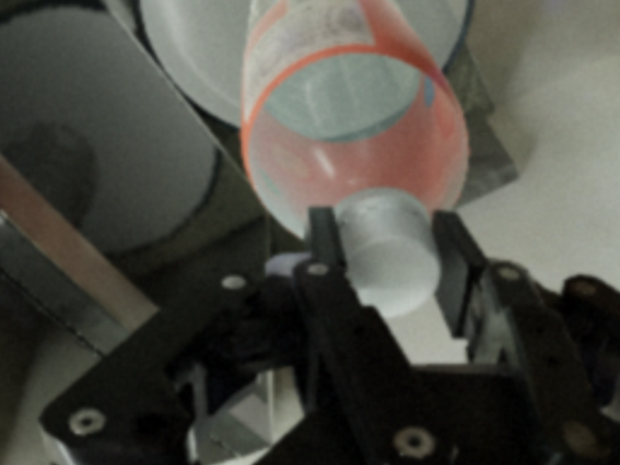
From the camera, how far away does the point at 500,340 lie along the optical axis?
0.106 meters

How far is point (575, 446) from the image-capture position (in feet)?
0.238

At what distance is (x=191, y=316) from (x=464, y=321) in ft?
0.233

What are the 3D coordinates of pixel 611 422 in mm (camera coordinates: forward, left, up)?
(88, -53, -32)

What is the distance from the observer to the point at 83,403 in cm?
8.2

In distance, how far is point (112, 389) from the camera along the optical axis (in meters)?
0.086

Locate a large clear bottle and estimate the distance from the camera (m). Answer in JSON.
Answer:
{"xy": [355, 63], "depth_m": 0.180}

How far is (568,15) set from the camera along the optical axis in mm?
576

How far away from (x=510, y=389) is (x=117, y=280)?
214 millimetres

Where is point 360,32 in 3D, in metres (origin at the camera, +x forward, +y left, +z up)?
(0.189, -0.017, 0.068)

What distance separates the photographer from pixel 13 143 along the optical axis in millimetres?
235

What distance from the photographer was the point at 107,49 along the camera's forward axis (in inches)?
14.20

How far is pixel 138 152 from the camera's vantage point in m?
0.340
